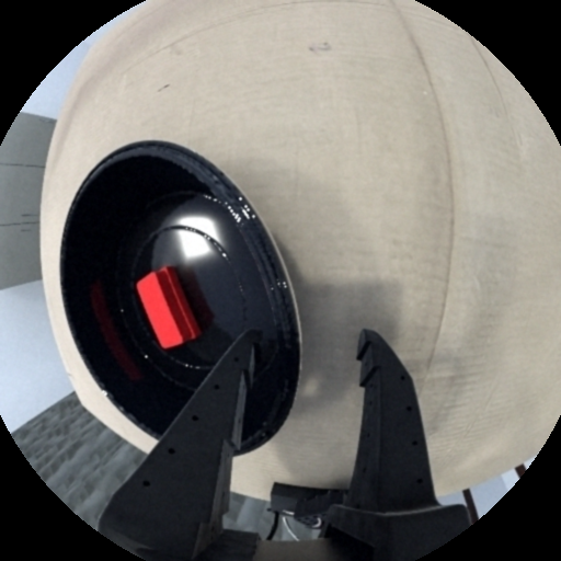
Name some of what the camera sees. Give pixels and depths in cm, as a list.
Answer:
- red block (167, 318): 9.0 cm

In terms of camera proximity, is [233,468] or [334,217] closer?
[334,217]

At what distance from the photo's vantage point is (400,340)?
86 mm

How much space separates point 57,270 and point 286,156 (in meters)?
0.275

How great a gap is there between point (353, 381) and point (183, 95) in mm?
189

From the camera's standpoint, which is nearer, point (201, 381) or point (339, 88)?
point (339, 88)

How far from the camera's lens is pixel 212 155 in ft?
0.295

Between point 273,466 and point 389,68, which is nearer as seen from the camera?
point 389,68

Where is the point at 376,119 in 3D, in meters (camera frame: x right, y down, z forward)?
(0.043, -0.072, 0.070)

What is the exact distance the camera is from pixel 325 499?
0.303 feet

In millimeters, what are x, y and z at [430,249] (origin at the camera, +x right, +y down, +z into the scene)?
(65, -14, 76)

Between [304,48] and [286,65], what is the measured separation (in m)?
0.017

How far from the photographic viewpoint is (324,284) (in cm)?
9.0

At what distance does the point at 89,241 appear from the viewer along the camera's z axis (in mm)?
88

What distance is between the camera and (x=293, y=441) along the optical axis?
112 millimetres

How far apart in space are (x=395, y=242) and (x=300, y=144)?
0.059 metres

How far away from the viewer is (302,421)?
0.351ft

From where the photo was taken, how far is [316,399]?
0.334 ft
